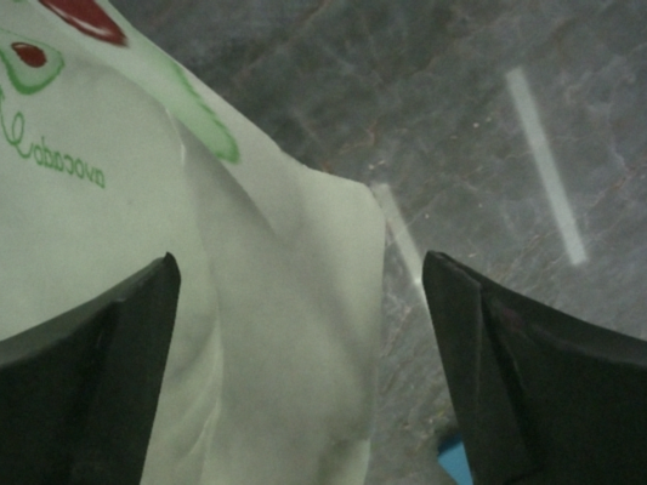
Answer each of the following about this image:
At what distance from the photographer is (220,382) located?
7.99 inches

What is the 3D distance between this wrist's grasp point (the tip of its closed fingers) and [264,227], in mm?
42

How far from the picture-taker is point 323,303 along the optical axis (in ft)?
0.330

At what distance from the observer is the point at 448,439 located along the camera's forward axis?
290 millimetres

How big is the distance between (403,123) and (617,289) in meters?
0.167

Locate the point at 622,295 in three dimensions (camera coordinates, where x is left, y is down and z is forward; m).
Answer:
(-0.180, 0.032, 0.278)

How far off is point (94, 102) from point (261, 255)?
17.7cm

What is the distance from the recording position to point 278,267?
0.100 m

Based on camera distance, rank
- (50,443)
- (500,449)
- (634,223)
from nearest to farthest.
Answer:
(50,443), (500,449), (634,223)

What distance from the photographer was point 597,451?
0.069 m

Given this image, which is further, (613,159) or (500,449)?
(613,159)

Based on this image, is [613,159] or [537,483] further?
[613,159]

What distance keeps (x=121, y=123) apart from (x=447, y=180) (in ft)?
0.589

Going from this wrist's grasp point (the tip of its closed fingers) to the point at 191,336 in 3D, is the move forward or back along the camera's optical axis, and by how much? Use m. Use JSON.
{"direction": "forward", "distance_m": 0.115}

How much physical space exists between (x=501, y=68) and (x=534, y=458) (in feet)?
0.693

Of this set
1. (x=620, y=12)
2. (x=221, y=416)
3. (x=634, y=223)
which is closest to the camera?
(x=221, y=416)

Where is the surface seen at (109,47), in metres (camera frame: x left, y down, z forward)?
(0.044, -0.040, 0.088)

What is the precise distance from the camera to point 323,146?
240 millimetres

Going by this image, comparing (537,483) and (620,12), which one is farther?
(620,12)

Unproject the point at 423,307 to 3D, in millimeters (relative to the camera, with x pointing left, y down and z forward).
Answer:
(-59, 39, 268)

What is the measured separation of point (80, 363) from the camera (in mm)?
89

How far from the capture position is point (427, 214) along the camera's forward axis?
0.836ft

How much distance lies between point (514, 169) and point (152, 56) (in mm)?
217

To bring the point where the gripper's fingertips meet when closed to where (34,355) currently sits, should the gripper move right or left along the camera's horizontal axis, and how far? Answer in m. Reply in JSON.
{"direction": "left", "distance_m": 0.042}

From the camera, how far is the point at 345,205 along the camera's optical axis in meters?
0.097

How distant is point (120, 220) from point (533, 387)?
0.218 m

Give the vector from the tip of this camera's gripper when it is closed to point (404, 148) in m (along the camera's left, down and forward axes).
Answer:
(-0.053, -0.054, 0.104)
